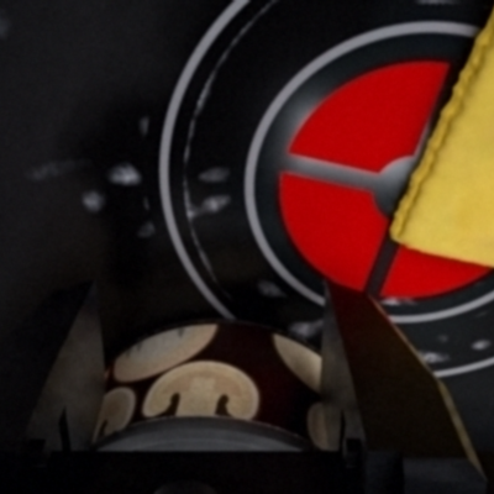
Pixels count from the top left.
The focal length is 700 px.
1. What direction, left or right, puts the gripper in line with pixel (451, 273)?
Right.
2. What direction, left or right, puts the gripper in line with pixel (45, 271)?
Left.
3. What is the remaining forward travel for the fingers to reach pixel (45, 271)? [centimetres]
~1.4 centimetres.
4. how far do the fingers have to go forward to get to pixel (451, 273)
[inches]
~0.3 inches.
